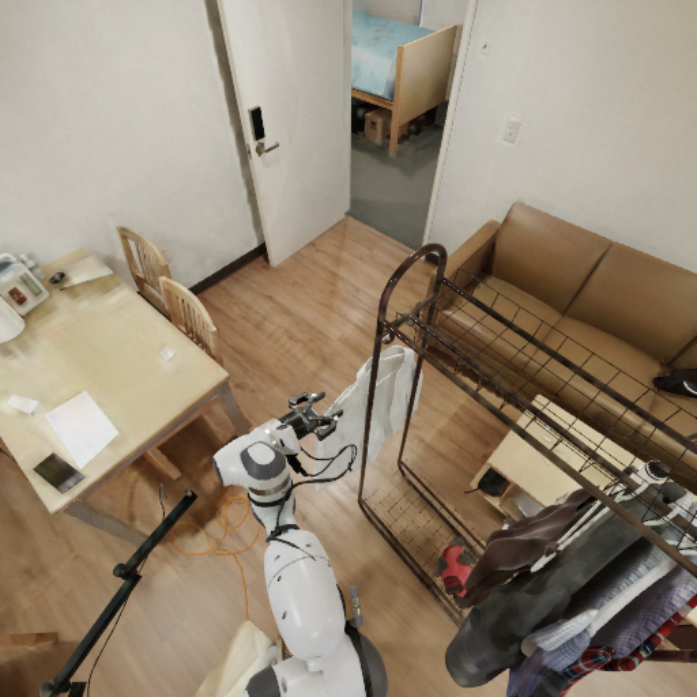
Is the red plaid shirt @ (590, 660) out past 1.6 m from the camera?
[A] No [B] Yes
[A] No
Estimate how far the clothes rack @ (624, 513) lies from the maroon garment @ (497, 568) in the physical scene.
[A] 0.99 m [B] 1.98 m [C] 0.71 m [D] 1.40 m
[C] 0.71 m
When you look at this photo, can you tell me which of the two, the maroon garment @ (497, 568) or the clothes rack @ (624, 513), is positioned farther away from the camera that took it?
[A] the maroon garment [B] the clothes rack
[A] the maroon garment
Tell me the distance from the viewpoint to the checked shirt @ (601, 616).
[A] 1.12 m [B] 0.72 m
[B] 0.72 m
